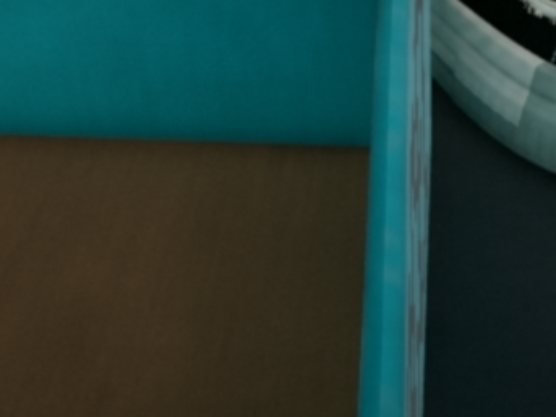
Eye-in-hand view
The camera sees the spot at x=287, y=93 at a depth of 44.6 centimeters.
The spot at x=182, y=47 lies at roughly 43.8 centimeters from the camera.
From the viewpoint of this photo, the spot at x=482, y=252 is 41.4 centimeters away.
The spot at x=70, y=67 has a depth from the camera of 44.9 centimeters.
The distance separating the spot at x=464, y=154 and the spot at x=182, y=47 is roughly 10.9 centimeters.
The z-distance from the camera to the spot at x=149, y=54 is 44.1 centimeters.
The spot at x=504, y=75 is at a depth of 44.8 centimeters.
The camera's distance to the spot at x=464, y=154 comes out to 45.7 centimeters.
